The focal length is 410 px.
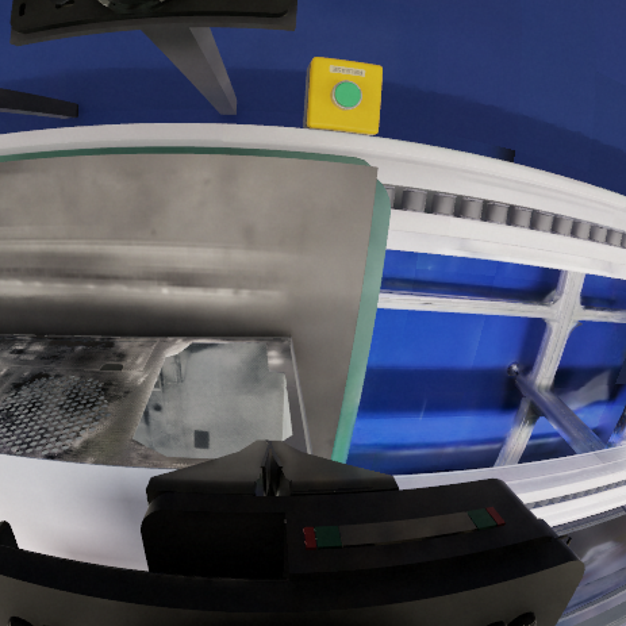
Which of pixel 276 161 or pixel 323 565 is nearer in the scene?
pixel 323 565

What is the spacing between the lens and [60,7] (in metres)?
0.194

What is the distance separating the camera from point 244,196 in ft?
0.937

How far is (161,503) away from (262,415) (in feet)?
0.972

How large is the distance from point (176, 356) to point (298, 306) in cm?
10.7

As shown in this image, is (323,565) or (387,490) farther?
(387,490)

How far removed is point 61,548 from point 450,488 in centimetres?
23.7

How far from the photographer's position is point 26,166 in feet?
0.820

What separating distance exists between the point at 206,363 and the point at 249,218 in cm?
12.2

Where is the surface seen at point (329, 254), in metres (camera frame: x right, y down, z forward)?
(0.012, -0.044, 0.310)

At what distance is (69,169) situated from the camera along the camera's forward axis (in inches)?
10.14

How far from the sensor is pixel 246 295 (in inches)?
12.34

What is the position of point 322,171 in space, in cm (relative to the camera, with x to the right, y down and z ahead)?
(0.8, -10.2, 28.6)

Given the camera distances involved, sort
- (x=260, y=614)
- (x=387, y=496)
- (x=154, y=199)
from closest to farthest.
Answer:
(x=260, y=614) → (x=387, y=496) → (x=154, y=199)

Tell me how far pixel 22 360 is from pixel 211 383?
0.517ft

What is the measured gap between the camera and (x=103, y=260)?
11.31 inches

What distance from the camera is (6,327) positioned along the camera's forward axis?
11.57 inches

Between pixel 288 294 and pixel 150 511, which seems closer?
pixel 150 511

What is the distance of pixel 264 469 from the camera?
0.088m

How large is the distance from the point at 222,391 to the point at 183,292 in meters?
0.091

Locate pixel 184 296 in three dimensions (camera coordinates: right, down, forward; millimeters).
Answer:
(-98, -13, 307)

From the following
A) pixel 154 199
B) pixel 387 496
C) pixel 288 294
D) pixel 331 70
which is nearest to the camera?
pixel 387 496

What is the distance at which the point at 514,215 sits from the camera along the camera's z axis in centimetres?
47.1
